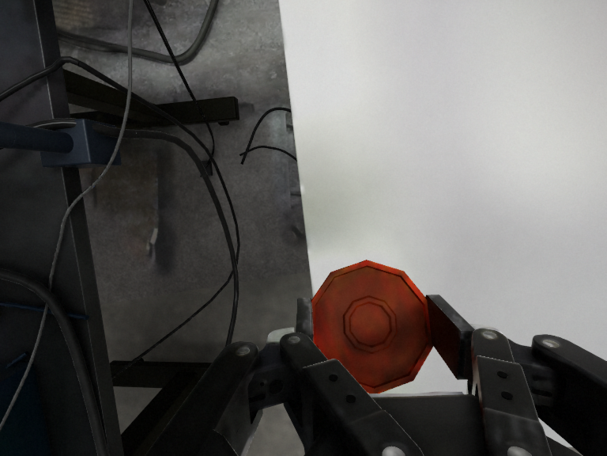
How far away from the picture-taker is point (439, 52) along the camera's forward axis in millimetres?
310

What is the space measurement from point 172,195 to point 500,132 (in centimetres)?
108.0

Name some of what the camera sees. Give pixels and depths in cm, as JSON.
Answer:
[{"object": "cable", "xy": [135, 133], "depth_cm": 41.6}]

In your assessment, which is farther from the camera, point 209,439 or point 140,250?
point 140,250

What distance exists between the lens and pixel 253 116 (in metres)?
1.076

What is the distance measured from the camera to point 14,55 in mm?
369

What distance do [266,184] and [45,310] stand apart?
2.527ft

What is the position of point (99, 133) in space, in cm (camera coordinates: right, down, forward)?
(-24.2, -11.2, 37.6)

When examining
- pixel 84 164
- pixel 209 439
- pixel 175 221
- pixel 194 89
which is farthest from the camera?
pixel 175 221

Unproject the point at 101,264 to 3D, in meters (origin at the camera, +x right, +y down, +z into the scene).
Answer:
(-0.789, 0.144, 1.242)

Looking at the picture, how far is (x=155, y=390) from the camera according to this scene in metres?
1.293

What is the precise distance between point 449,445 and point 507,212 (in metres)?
0.310

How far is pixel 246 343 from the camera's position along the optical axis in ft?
0.382

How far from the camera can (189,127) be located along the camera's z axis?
1112 millimetres

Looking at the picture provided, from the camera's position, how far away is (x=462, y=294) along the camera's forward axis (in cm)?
34.1

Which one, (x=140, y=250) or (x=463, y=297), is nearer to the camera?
(x=463, y=297)

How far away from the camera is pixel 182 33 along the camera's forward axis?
106.8 cm

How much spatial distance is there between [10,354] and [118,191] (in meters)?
0.862
